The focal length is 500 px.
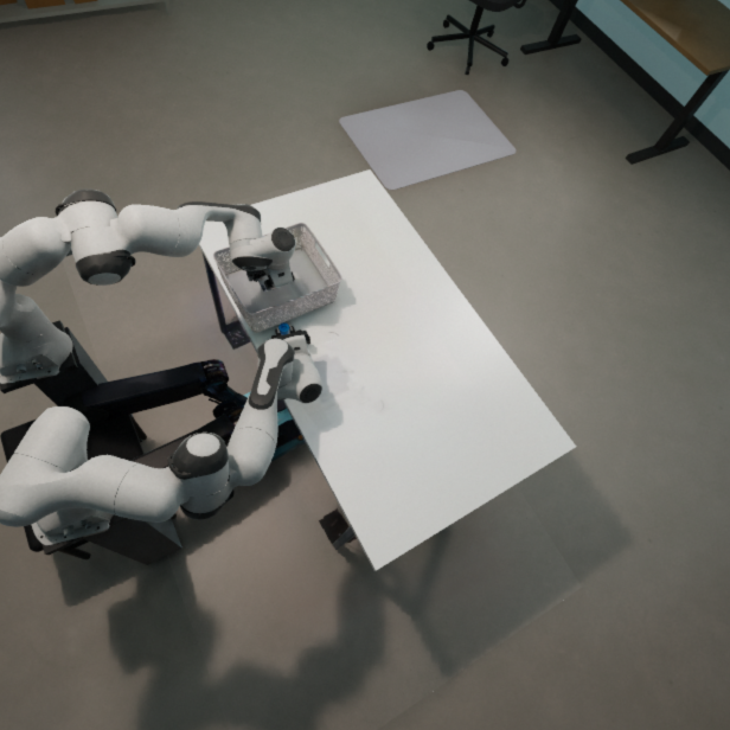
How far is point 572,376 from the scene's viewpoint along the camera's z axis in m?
2.66

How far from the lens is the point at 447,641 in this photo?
1992 millimetres

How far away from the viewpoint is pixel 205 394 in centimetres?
181.4

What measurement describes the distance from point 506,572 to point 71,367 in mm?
1856

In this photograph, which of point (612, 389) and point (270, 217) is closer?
point (270, 217)

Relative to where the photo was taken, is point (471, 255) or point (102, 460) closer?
point (102, 460)

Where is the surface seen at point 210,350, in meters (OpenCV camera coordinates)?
(-0.756, -0.072, 2.435)

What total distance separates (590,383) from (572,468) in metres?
0.51

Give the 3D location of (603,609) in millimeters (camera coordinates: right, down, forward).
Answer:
(1026, 1052, 2133)

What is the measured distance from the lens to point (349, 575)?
6.741 ft

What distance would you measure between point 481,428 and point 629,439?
1353 mm

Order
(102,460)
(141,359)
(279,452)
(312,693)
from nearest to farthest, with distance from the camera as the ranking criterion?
(102,460), (312,693), (279,452), (141,359)

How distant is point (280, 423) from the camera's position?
2273 millimetres

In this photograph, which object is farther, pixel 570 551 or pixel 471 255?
pixel 471 255

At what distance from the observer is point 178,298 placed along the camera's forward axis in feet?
8.35

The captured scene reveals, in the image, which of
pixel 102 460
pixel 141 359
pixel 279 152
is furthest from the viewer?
pixel 279 152

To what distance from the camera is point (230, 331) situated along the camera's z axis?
2.50 metres

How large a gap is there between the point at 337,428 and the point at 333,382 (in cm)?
15.8

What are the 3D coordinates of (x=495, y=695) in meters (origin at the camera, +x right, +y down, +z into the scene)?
(0.510, 1.286, 1.930)

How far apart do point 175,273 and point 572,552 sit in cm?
236.3

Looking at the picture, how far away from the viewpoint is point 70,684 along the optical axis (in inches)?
69.36

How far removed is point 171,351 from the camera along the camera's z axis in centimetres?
240.3

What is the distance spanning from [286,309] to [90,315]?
53.24 inches
